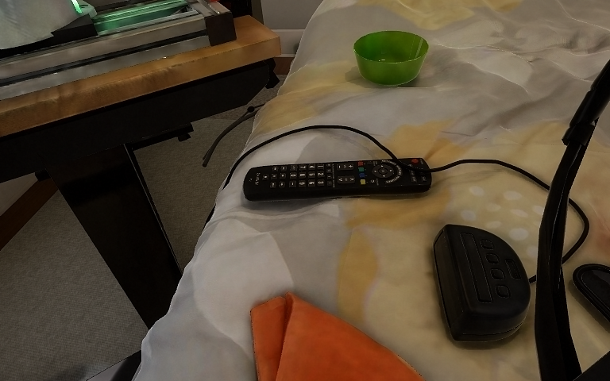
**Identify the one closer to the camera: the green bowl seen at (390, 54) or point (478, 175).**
Point (478, 175) is closer to the camera.

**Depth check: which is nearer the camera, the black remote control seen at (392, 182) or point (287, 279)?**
It's point (287, 279).

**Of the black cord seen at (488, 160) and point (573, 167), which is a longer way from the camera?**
The black cord seen at (488, 160), it's more distant.

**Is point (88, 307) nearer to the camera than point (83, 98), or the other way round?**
It's point (83, 98).

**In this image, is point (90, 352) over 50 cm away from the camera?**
yes

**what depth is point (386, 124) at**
Point (386, 124) sits about 54.1 cm away.

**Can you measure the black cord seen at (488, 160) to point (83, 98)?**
Best guess: 48.6 cm.

